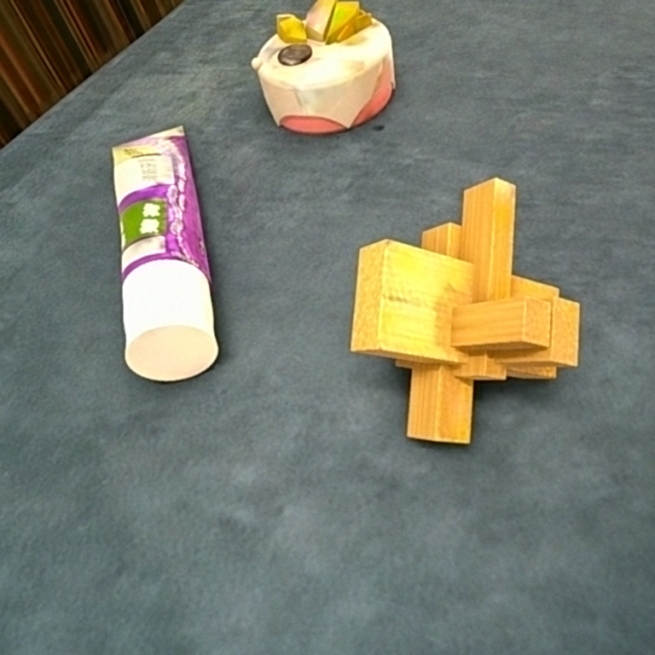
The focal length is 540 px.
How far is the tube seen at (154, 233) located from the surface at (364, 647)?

15.8 centimeters.

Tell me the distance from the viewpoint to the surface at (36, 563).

17.2 centimeters.

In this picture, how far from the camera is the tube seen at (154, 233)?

20.8 centimeters.

